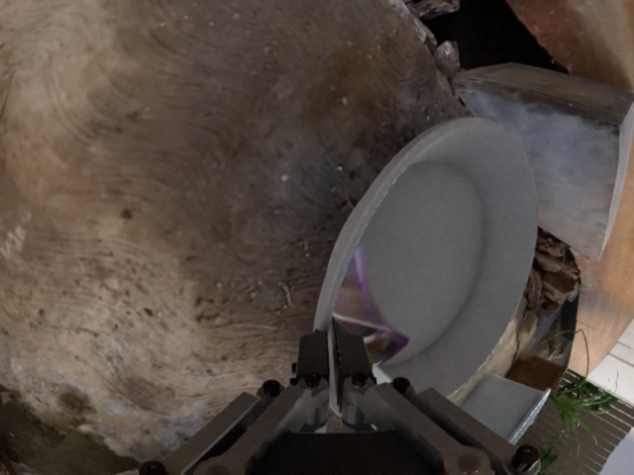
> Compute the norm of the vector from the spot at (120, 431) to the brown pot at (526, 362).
84.6 centimeters.
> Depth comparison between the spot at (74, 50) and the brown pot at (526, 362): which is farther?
The brown pot at (526, 362).
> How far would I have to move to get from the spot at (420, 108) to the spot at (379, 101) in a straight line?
4.7 centimeters.
